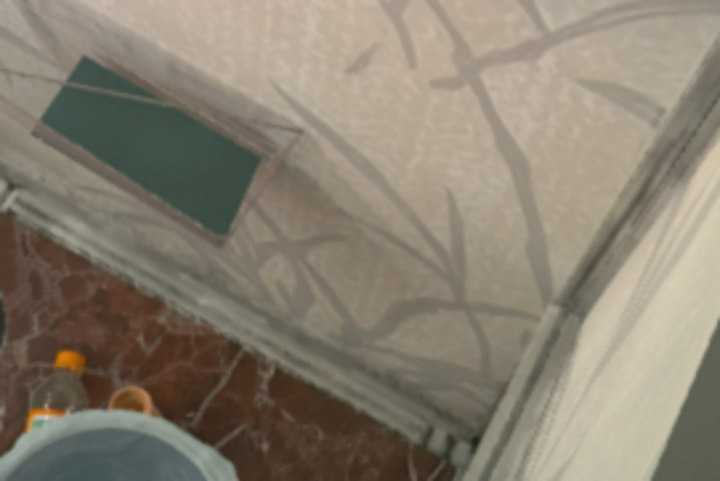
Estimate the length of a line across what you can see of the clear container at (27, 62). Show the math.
Physical size: about 12.2 cm
Opposite edges: (79, 161), (145, 56)
Apparent size = sqrt((145 - 79)^2 + (161 - 56)^2) = 124 px
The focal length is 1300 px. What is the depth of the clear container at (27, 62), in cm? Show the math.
Depth = focal length * physical size / apparent size = 1300 * 12.2 / 124 = 127.9 cm
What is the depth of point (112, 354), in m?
1.491
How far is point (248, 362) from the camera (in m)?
1.502
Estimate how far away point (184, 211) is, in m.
1.244
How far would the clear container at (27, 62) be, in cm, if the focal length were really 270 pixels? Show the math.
Depth = focal length * physical size / apparent size = 270 * 12.2 / 124 = 26.6 cm
